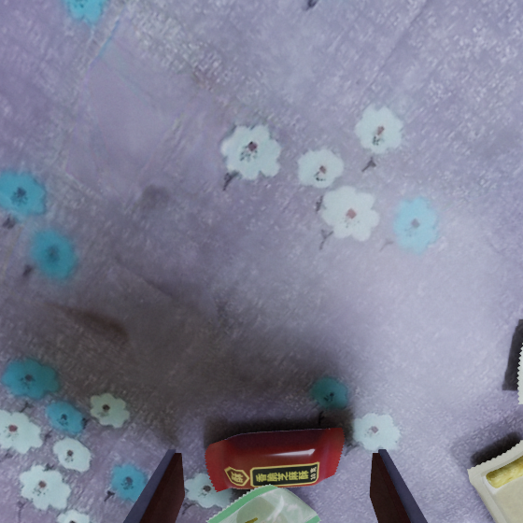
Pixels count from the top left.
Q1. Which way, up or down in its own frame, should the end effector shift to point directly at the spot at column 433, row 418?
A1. up

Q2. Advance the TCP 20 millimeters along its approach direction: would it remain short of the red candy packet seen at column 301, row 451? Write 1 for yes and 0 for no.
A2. 0

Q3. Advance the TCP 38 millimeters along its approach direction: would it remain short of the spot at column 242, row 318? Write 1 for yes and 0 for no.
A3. 0

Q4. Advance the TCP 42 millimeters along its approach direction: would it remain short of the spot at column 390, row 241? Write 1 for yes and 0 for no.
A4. 0

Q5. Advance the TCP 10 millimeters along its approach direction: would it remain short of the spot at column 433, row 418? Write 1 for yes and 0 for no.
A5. 1

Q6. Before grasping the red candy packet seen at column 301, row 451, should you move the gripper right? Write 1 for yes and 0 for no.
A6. 1

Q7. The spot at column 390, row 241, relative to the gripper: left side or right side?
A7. right

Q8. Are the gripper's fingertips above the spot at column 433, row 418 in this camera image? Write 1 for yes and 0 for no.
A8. 0

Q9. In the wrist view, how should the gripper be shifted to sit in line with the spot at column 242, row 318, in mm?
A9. left: 17, up: 66

